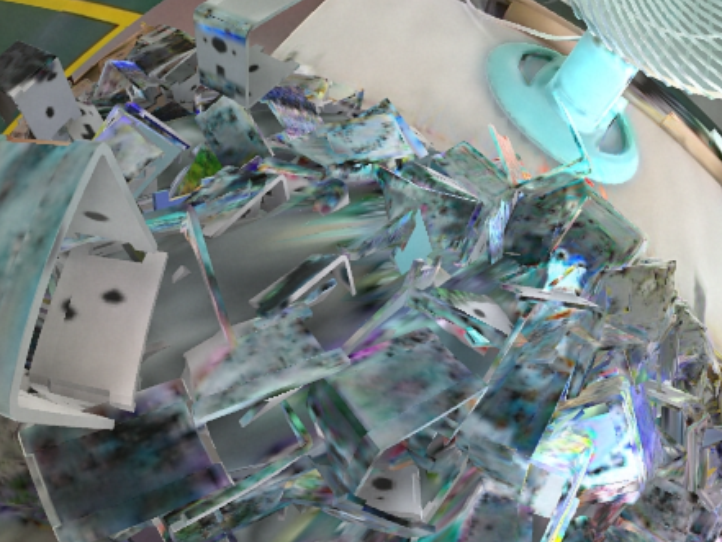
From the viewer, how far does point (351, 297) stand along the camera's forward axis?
10.9 centimetres

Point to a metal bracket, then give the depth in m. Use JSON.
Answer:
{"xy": [446, 248], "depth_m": 0.154}

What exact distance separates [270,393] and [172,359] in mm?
23

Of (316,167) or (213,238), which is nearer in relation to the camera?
(213,238)

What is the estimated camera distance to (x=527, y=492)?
9.3 centimetres

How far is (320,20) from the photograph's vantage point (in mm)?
309

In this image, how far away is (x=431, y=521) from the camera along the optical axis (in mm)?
87

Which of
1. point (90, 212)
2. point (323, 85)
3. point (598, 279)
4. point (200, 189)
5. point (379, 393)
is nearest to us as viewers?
point (90, 212)

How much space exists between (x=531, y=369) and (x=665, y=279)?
0.076 metres

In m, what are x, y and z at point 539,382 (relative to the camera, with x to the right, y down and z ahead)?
(0.051, 0.031, 0.105)

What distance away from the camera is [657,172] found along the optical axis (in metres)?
0.346

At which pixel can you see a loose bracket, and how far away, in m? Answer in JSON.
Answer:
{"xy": [33, 200], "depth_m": 0.035}

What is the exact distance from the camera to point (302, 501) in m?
0.082

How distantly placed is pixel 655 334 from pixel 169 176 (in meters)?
0.195

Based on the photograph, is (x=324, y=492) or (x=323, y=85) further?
(x=323, y=85)

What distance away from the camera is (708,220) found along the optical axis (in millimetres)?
347

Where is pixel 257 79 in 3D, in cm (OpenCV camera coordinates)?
(-3.6, -6.9, 13.0)

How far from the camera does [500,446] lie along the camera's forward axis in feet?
0.300

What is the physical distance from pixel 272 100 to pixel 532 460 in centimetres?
13.9
